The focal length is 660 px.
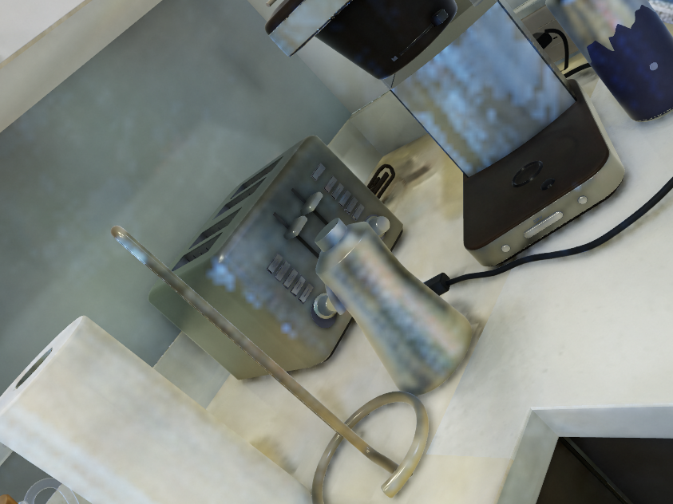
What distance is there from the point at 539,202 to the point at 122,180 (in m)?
0.665

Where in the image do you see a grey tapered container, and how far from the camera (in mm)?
(353, 282), 603 mm

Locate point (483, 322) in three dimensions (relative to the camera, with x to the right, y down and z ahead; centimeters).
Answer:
(14.3, 6.9, 64.1)

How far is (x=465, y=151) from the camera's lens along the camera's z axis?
2.630 feet

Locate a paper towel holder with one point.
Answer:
(247, 346)

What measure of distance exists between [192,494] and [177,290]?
0.559 ft

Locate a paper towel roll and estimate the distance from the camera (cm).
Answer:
(165,478), 54.6 cm

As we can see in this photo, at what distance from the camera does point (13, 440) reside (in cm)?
52.2

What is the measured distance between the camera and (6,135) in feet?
3.143

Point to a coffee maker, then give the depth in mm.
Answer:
(549, 178), 668 mm

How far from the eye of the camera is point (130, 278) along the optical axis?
1016mm

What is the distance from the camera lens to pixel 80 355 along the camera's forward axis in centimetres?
53.1

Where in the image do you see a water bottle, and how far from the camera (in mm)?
(625, 16), 621 mm

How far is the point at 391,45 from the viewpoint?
1.995ft

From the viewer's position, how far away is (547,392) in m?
0.508

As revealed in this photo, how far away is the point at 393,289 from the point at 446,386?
102 millimetres

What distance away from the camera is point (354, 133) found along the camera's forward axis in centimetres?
132.0

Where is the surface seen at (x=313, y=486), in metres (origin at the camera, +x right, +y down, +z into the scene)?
(-0.022, 0.222, 0.631)

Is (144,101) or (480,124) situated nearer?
(480,124)

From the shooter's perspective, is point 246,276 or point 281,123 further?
point 281,123

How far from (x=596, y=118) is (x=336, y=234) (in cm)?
33.0

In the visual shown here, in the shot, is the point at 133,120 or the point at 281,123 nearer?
the point at 133,120
